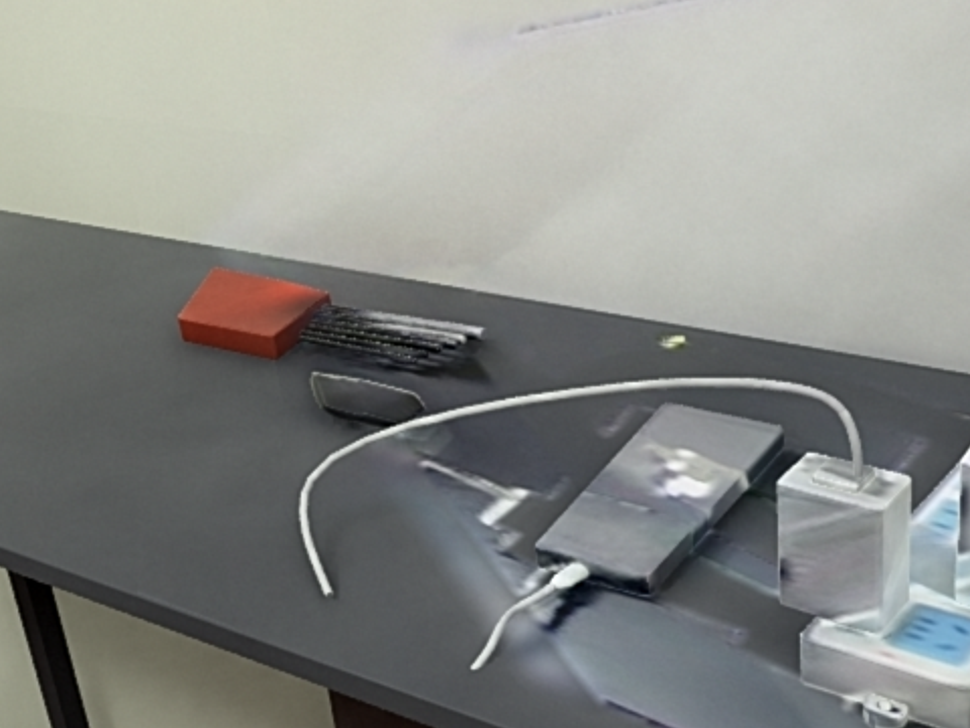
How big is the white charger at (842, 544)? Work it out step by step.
True span ≈ 7.1 cm
Endpoints: (841, 622), (845, 461)
Apparent span = sqrt((845 - 841)^2 + (622 - 461)^2) = 161 px
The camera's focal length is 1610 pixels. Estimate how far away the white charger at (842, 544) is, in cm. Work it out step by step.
Depth = focal length * true span / apparent span = 1610 * 7.1 / 161 = 71.0 cm
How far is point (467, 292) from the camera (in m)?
1.161
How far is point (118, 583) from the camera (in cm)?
86.8
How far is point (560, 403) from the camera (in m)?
0.982
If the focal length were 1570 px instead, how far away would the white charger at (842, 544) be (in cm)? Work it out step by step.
Depth = focal length * true span / apparent span = 1570 * 7.1 / 161 = 69.2 cm
